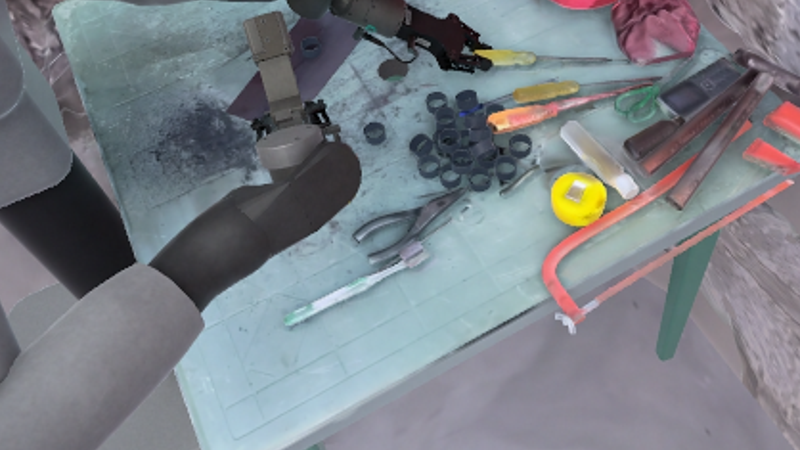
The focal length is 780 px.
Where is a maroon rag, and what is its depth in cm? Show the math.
Location: (674, 25)
Edge pixels: (614, 33), (696, 17)
Size in the image = sqrt((696 - 614)^2 + (33 - 17)^2) = 84 px
Real size ≈ 11.7 cm
Depth = focal length * real size / size in the image = 780 * 11.7 / 84 = 108.6 cm
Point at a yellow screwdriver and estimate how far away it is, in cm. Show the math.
Location: (517, 58)
Edge pixels: (488, 57), (606, 57)
Size in the image = 606 - 488 = 118 px
Real size ≈ 16.8 cm
Depth = focal length * real size / size in the image = 780 * 16.8 / 118 = 111.1 cm
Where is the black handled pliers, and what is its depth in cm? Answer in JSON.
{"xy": [412, 234], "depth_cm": 96.3}
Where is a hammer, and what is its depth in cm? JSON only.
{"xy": [714, 108], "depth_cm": 100.7}
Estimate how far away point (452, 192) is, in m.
0.995
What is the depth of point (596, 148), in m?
0.989
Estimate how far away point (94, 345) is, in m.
0.539
